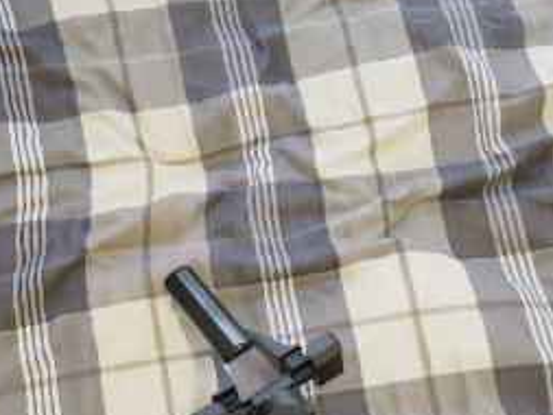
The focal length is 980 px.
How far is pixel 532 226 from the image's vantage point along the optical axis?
128.7 cm

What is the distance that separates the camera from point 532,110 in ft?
4.308

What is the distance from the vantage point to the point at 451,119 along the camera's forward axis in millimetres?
1324

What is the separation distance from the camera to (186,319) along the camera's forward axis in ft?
4.012

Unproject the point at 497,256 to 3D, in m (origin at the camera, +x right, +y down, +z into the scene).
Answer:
(0.281, 0.065, 1.291)

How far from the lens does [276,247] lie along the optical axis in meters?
1.256

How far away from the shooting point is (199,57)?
52.99 inches

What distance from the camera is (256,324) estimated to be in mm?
1228

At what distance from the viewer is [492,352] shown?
121.4 cm

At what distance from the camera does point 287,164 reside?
1.309 meters

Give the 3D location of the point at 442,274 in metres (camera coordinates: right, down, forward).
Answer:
(0.205, 0.085, 1.247)
